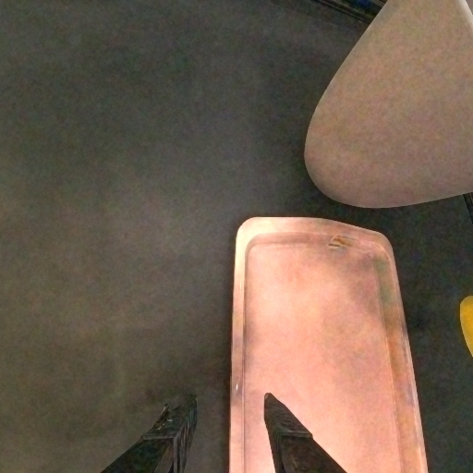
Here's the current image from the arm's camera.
Q: Work out how much the end effector should move sideways and vertically to point at the point at (396, 249).
A: Right by 16 cm and up by 6 cm.
Q: what correction lines the end effector up with the point at (10, 42)? horizontal and vertical
A: Left by 13 cm and up by 20 cm.
Q: Along the gripper's forward direction, how far do the fingertips have left to the point at (396, 249)?
A: 10 cm.
Q: Compute the x-y correction (end-effector frame, no approach) needed to point the gripper at the point at (345, 333).
A: Right by 9 cm and up by 0 cm.
